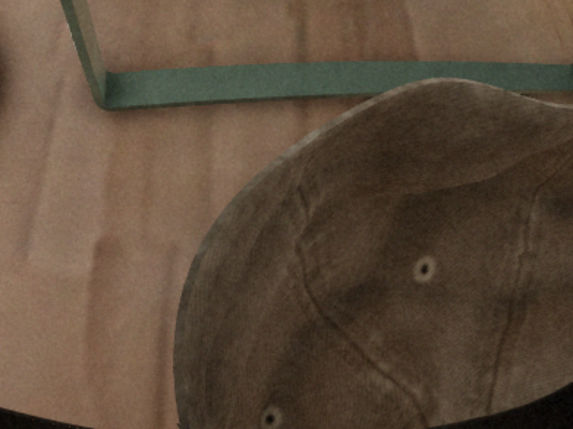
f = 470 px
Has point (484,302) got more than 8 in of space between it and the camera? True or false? false
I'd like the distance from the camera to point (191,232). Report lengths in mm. Its depth is about 147 mm.
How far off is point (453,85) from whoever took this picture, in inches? Around 3.1 in.
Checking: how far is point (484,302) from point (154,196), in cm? Around 11.2 cm.
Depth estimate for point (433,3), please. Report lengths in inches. About 7.9 in.
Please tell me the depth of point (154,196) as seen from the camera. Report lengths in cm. Somewhere near 14.9 cm.
